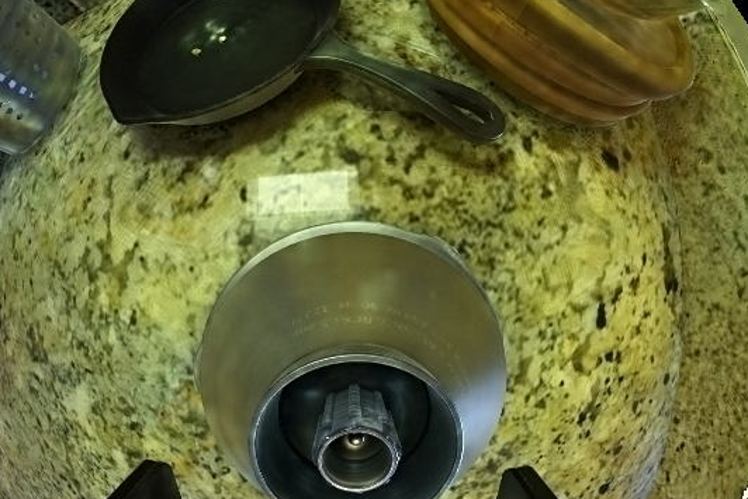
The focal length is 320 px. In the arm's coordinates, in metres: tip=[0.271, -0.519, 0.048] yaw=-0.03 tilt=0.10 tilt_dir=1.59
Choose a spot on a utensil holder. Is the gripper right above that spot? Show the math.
Utensil holder: pixel (55, 85)
Where the gripper would land: (335, 483)
Offset right in the image ≈ -0.221 m
Offset up in the image ≈ 0.197 m
Image right, in the arm's axes = (cos(yaw), sin(yaw)) = (cos(-0.03), sin(-0.03)) = (1.000, -0.030)
Image up, in the arm's axes = (-sin(yaw), cos(yaw)) = (0.030, 1.000)
Move = offset right * image right + offset up * image up = -0.221 * (1.000, -0.030) + 0.197 * (0.030, 1.000) = (-0.215, 0.204) m
New position = tip + move = (0.271, -0.519) + (-0.215, 0.204) = (0.056, -0.315) m
Distance to move = sqrt((-0.215)^2 + 0.204^2) = 0.296 m
Lined up (within 0.02 m)? 0.296 >= 0.02, so no
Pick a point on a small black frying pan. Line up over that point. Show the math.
Small black frying pan: pixel (269, 11)
Where the gripper would land: (335, 483)
Offset right in the image ≈ -0.049 m
Offset up in the image ≈ 0.227 m
Image right, in the arm's axes = (cos(yaw), sin(yaw)) = (cos(-0.03), sin(-0.03)) = (1.000, -0.030)
Image up, in the arm's axes = (-sin(yaw), cos(yaw)) = (0.030, 1.000)
Move = offset right * image right + offset up * image up = -0.049 * (1.000, -0.030) + 0.227 * (0.030, 1.000) = (-0.042, 0.228) m
New position = tip + move = (0.271, -0.519) + (-0.042, 0.228) = (0.229, -0.291) m
Distance to move = sqrt((-0.042)^2 + 0.228^2) = 0.232 m
Lined up before the move (within 0.02 m)? 0.232 >= 0.02, so no
